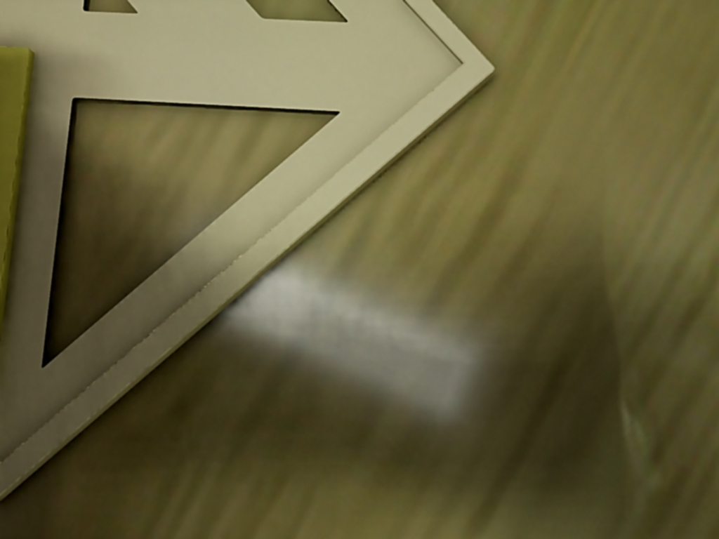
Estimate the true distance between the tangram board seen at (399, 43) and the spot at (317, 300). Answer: approx. 2.1 inches
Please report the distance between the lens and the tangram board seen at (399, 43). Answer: approx. 6.3 inches
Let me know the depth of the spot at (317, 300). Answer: approx. 6.2 inches
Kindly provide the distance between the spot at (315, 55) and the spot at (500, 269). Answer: approx. 2.2 inches
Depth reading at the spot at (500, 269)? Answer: approx. 6.2 inches
